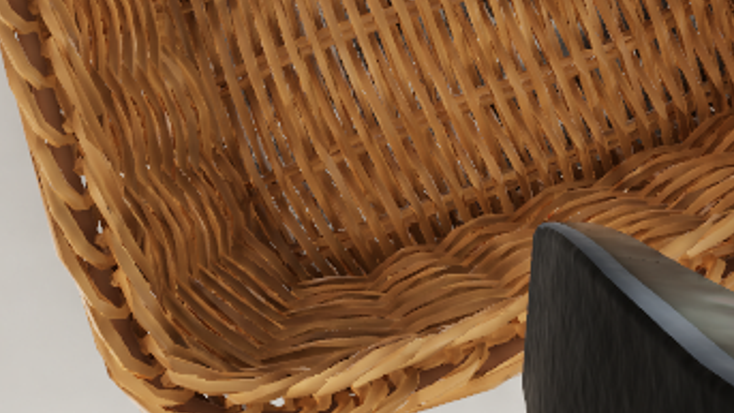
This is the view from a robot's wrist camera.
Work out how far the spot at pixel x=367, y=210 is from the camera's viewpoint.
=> 229 mm
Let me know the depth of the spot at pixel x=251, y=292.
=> 207 mm
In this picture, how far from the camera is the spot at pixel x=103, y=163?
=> 180 mm
